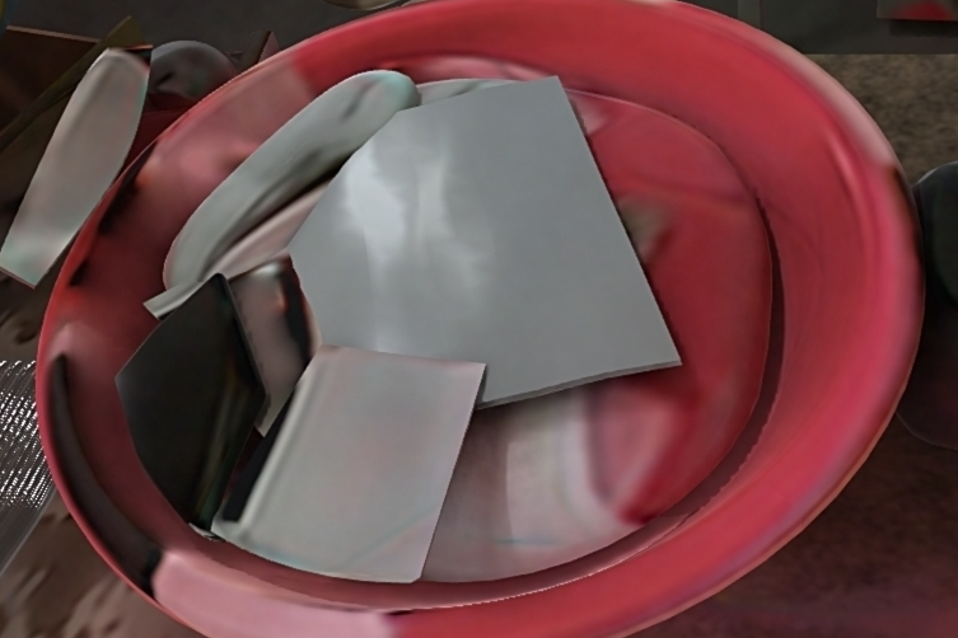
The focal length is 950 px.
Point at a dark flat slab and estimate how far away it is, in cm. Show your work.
Pixel: (178, 435)
Edge pixels: (131, 437), (265, 392)
Size in pixels = √((265 - 131)² + (437 - 392)²) = 141 px
True size ≈ 5.5 cm
Distance from the camera = focal length · true size / size in pixels = 950 · 5.5 / 141 = 37.1 cm
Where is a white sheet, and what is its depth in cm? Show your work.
Pixel: (520, 187)
Edge pixels: (318, 325), (614, 208)
Size in pixels = √((614 - 318)² + (325 - 208)²) = 318 px
True size ≈ 13.7 cm
Distance from the camera = focal length · true size / size in pixels = 950 · 13.7 / 318 = 40.9 cm
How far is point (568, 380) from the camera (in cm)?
34.8
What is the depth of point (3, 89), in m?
1.090
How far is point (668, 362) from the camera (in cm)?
35.2
